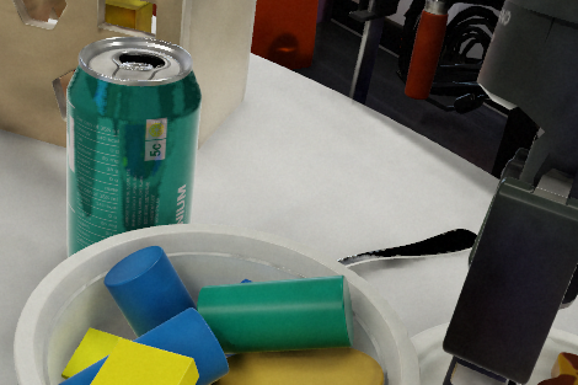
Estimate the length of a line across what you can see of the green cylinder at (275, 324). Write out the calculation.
True size ≈ 2.9 cm
Edge pixels: (272, 280), (278, 351)
Size in the image = √((278 − 272)² + (351 − 280)²) = 71 px
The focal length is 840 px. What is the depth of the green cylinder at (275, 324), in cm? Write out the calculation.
Distance from the camera = focal length × true size ÷ size in the image = 840 × 2.9 ÷ 71 = 34.3 cm
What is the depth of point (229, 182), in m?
0.54
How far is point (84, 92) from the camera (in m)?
0.38
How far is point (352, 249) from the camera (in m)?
0.48
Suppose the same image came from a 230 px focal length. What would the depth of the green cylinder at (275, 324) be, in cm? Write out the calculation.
Distance from the camera = focal length × true size ÷ size in the image = 230 × 2.9 ÷ 71 = 9.4 cm
